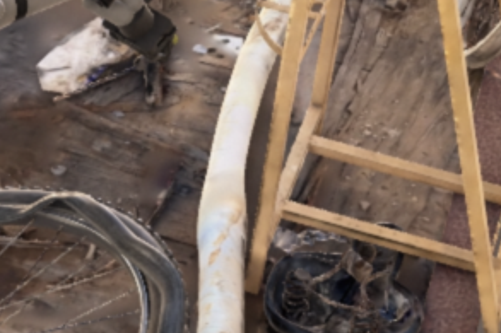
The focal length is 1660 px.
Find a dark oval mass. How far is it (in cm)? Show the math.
Position in the image: (332, 313)
Edges: (267, 280), (422, 319)
Size in pixels = √((422 − 267)² + (319 − 280)²) = 160 px
True size ≈ 21.9 cm
Depth = focal length × true size ÷ size in pixels = 1660 × 21.9 ÷ 160 = 227.2 cm
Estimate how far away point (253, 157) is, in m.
2.554
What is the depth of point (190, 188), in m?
2.505
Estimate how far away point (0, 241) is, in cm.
241.6
